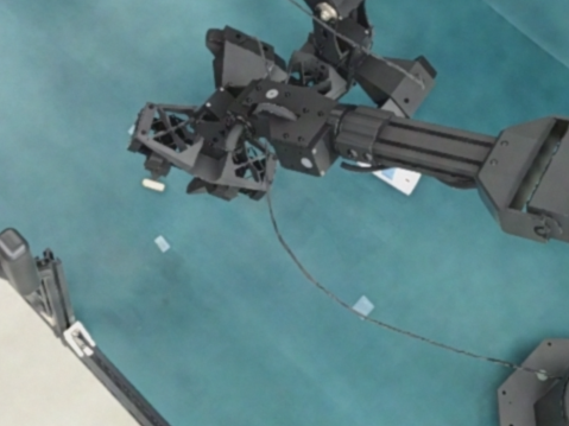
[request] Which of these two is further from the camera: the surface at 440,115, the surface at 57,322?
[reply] The surface at 440,115.
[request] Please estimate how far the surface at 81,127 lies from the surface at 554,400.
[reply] 61.8 centimeters.
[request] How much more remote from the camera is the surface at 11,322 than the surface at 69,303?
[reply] 80.7 centimeters.
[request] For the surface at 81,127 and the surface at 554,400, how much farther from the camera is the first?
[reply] 18.6 centimeters.
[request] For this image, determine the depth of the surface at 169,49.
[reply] 123.3 centimeters.
